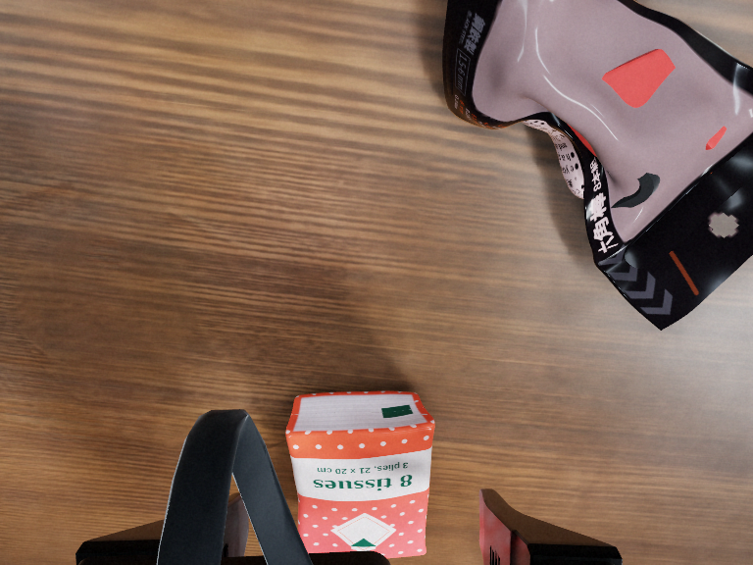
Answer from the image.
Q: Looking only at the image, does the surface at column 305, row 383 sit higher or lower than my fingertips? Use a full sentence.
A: The surface at column 305, row 383 is higher in the image.
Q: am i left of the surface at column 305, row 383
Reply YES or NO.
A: NO
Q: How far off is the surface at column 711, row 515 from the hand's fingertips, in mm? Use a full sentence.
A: Distance from the claw tips to the surface at column 711, row 515 is estimated at 181 mm.
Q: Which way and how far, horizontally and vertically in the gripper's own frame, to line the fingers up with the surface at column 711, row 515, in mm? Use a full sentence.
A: Aligning the claw with the surface at column 711, row 515 in gripper coordinates takes 166 mm to the right and 34 mm down.
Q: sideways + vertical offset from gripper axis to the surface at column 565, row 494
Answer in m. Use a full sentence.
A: In gripper coordinates, pointing the fingers straight at the surface at column 565, row 494 calls for a shift of 0.094 m to the right and 0.021 m down.
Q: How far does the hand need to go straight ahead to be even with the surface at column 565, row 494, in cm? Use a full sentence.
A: In the gripper's forward direction, the gap from the tips to the surface at column 565, row 494 measures 5.7 cm.
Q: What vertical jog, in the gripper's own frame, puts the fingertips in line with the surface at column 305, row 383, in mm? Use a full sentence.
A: The up/down move of the end effector in its own frame that lines it up with the surface at column 305, row 383 is 40 mm up.
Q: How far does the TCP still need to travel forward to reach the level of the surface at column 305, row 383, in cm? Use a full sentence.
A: The surface at column 305, row 383 lies ahead of the gripper tips, along the gripper axis, by 3.3 cm.
